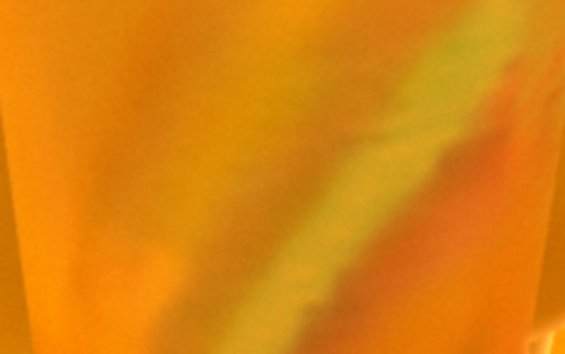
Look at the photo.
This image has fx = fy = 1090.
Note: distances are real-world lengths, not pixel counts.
**How far is it from the spot at pixel [95, 61] over to the spot at pixel [141, 15]?**
The distance is about 0.006m.

**How far is it from the spot at pixel [66, 153] over to the spot at pixel [411, 304]?**
The distance is about 0.029m.

**How far is it from the spot at pixel [175, 183] over to the spot at pixel [423, 345]?**
The distance is about 0.025m.

**Compute the depth of the spot at pixel [95, 61] in camera coordinates.**
Estimated at 0.077m.

